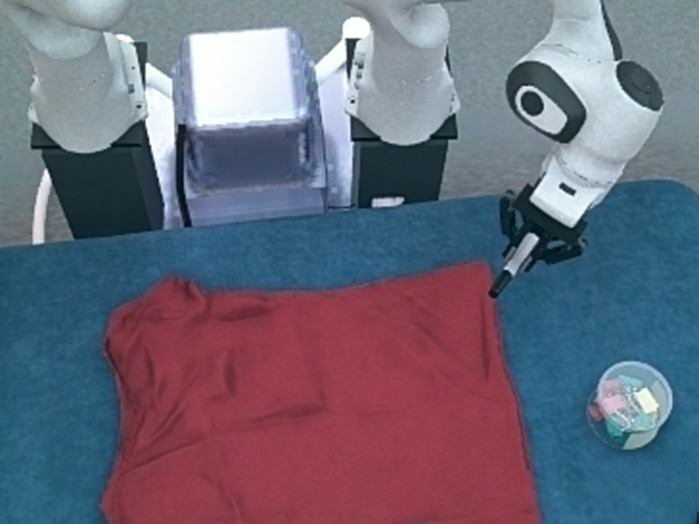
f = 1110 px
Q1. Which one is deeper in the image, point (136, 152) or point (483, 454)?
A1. Looks like point (136, 152).

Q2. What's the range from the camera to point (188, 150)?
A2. Looks like 1.83 m.

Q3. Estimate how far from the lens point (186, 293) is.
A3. Roughly 1.60 m.

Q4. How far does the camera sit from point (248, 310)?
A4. Roughly 1.60 m from the viewpoint.

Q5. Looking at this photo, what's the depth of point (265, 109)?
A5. 1.77 m.

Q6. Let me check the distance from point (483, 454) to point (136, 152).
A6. I'd say 0.74 m.

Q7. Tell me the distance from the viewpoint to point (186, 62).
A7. 1.82 m.

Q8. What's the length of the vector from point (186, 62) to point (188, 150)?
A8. Best guess: 0.14 m.

